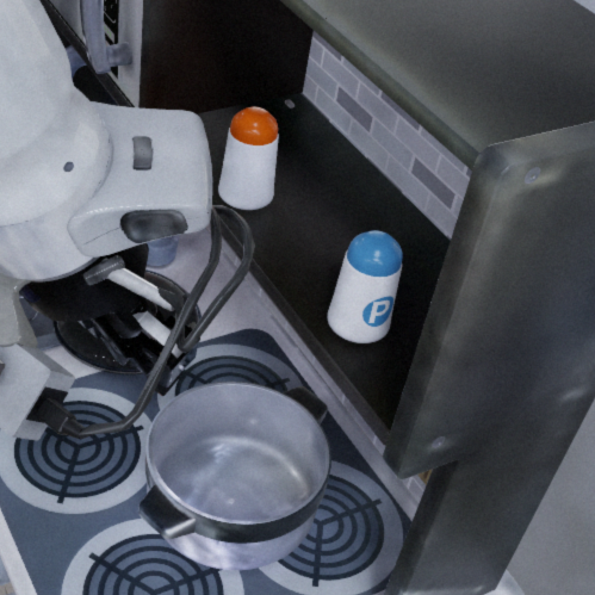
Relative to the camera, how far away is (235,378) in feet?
2.56

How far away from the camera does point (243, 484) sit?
2.295ft

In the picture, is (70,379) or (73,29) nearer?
(70,379)

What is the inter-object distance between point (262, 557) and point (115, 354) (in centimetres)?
16.6

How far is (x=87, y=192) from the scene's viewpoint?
1.504 ft

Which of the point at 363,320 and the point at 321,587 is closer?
the point at 363,320

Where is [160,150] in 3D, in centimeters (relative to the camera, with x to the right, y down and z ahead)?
(-6.7, -7.2, 48.2)

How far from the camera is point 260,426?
71.6 centimetres

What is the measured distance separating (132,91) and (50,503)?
0.29m

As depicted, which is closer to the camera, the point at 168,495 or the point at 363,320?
the point at 363,320

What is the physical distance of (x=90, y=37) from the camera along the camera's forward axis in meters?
0.63

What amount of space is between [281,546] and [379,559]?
76 millimetres

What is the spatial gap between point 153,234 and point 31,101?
0.328 ft

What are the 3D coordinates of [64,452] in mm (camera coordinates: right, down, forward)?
(-168, 112, 701)

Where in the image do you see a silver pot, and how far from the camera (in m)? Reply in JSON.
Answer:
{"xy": [231, 456], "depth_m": 0.718}

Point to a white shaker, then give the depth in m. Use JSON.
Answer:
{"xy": [369, 301], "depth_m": 0.505}

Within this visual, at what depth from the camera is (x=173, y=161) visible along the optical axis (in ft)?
1.57

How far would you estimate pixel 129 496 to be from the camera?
68.1 centimetres

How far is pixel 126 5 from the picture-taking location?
638 millimetres
